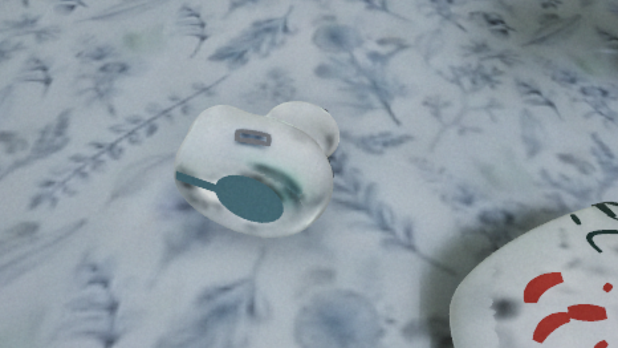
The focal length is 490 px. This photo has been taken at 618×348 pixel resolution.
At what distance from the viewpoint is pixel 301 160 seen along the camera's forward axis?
0.175 m

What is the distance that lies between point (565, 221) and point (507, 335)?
1.65 inches

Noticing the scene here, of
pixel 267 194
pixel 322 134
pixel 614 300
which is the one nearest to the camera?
pixel 614 300

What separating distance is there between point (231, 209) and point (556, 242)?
108mm

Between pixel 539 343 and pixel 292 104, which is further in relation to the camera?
pixel 292 104

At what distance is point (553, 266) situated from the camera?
130 millimetres

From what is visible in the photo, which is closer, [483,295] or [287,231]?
[483,295]

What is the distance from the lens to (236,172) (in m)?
0.170

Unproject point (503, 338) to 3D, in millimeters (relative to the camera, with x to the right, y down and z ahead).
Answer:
(50, 42, 126)

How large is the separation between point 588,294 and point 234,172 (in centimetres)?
11.2

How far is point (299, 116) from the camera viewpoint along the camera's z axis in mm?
201

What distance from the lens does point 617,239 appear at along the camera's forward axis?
0.435 ft

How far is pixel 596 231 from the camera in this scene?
13.5 cm

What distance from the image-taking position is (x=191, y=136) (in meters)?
0.184

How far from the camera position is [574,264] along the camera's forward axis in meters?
0.129

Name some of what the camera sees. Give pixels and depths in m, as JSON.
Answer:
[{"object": "small white figurine", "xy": [272, 195], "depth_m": 0.171}]

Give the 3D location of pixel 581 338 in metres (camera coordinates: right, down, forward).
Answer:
(0.066, 0.040, 0.116)

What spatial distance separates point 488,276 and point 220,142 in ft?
0.321
